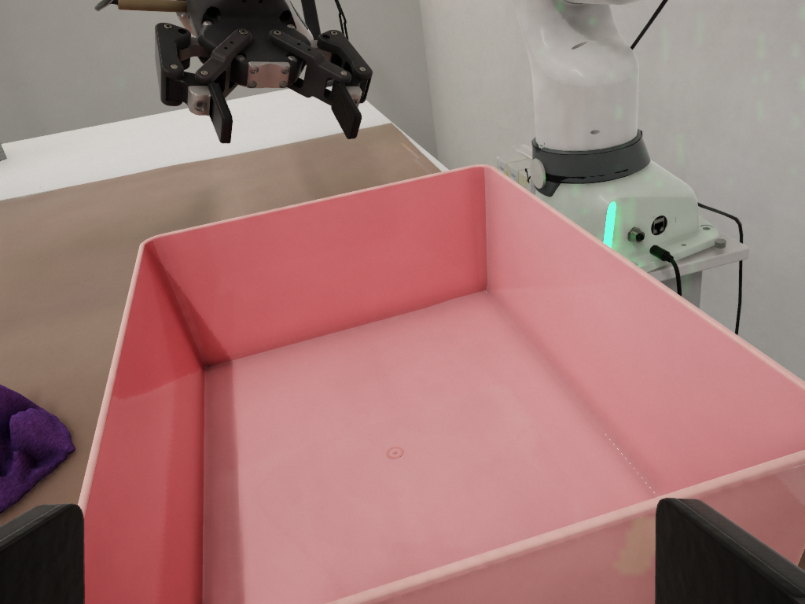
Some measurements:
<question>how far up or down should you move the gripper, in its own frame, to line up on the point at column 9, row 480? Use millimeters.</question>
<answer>Shift 65 mm down.</answer>
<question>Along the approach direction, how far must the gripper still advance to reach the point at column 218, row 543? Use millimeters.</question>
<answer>213 mm along the approach axis.</answer>
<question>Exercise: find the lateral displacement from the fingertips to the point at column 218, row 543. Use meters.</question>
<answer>My estimate is 0.084 m left.</answer>
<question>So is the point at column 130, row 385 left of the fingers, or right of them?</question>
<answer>Pretty sure it's left.</answer>
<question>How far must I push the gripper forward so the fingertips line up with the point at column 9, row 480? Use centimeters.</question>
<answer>The point at column 9, row 480: 26.8 cm.</answer>
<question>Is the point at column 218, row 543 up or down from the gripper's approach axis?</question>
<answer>It's down in the gripper's frame.</answer>
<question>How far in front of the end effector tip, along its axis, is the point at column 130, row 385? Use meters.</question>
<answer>It's 0.196 m.</answer>
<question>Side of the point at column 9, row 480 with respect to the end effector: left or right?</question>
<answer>The answer is left.</answer>
